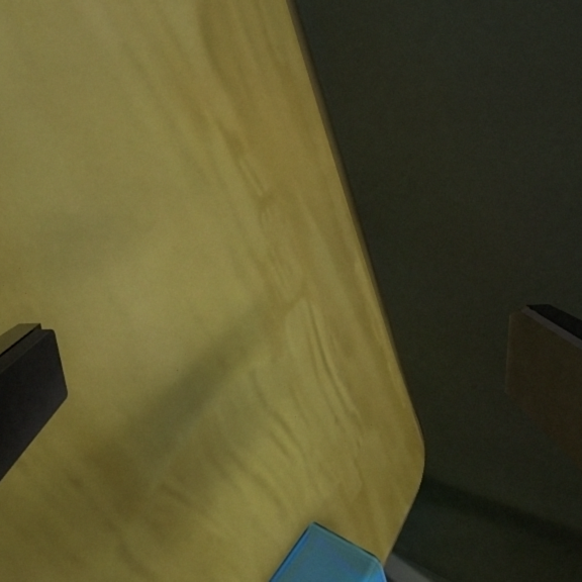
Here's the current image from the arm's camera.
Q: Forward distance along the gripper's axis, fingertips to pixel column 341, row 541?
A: about 9.3 cm
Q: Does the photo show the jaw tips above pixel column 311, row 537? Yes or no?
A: yes
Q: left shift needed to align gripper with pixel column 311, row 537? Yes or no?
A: no
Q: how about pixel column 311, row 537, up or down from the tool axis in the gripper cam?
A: down
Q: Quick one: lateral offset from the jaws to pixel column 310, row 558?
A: 2.1 cm to the right
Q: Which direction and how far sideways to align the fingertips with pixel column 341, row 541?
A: 3.6 cm to the right
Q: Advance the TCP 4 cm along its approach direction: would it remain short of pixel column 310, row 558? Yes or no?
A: yes
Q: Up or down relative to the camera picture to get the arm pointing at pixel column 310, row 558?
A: down
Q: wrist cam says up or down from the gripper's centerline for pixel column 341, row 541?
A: down
